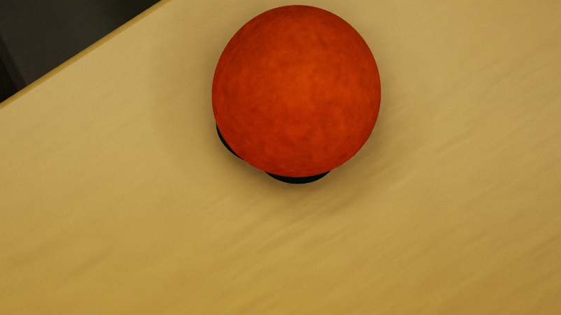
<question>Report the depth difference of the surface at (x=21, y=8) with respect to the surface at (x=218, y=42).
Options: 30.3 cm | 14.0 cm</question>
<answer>14.0 cm</answer>
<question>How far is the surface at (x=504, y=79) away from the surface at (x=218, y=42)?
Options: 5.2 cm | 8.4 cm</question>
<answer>8.4 cm</answer>
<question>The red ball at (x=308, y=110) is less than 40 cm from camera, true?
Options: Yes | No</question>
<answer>No</answer>
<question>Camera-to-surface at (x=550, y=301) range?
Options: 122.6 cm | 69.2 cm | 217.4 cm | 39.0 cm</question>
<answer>69.2 cm</answer>
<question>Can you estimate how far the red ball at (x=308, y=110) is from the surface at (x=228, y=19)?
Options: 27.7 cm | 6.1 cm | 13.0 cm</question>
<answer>6.1 cm</answer>
